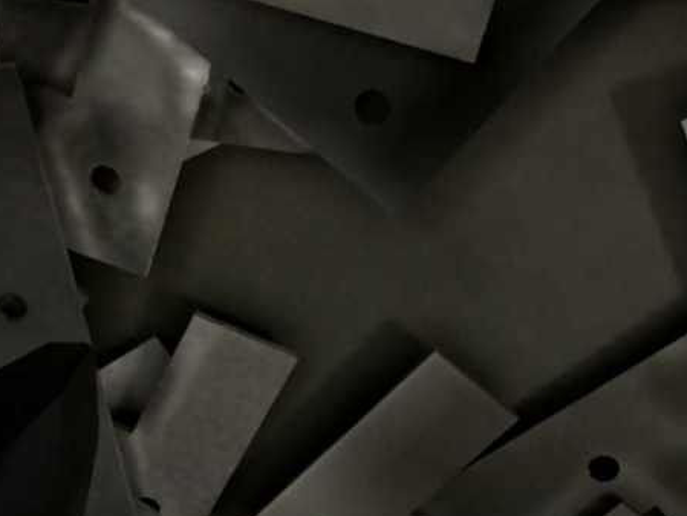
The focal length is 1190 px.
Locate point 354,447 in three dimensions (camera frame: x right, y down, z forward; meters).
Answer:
(0.002, 0.030, 0.193)

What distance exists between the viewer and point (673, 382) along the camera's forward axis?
0.187m

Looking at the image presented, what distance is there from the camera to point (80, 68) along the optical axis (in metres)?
0.166

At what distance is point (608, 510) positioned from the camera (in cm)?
19.6

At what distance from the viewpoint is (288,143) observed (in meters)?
0.171

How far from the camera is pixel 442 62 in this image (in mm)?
159

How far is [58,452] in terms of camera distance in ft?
0.313

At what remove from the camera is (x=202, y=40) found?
0.159m

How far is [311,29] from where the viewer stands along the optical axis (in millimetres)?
158

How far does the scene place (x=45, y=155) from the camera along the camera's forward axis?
0.173m
